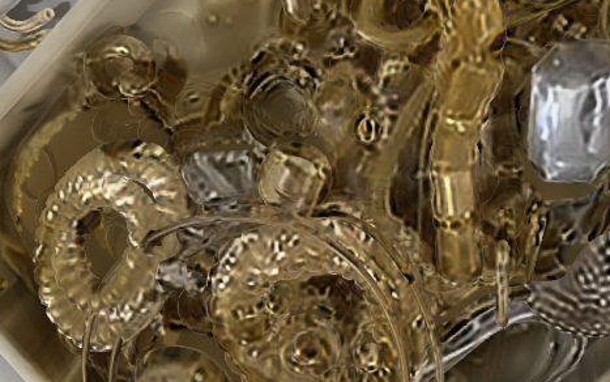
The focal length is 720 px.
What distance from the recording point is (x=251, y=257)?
0.138 meters

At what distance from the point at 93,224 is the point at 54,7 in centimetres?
5.0

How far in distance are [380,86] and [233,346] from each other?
0.192ft

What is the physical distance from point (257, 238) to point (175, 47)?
48mm

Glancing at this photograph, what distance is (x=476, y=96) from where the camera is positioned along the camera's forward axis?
0.420 ft

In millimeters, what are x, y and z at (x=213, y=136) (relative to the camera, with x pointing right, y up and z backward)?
(-19, 11, -150)

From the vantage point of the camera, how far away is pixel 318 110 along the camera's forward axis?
0.465 ft

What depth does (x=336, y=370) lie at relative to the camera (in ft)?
0.471

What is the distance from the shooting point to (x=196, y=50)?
15.5 cm

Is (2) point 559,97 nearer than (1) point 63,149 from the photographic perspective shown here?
Yes

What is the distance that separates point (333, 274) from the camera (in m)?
0.141

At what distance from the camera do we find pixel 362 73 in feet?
0.470

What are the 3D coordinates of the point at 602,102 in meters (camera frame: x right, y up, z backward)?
(0.052, 0.016, -0.125)

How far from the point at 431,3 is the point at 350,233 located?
4.7 cm

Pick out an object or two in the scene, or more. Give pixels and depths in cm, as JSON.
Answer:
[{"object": "checkered curved earring", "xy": [596, 284], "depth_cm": 12.4}, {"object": "clear faceted crystal", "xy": [563, 140], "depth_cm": 12.7}, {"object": "ribbed gold jewellery", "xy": [59, 236], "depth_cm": 15.3}]

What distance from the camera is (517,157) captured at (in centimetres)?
13.6
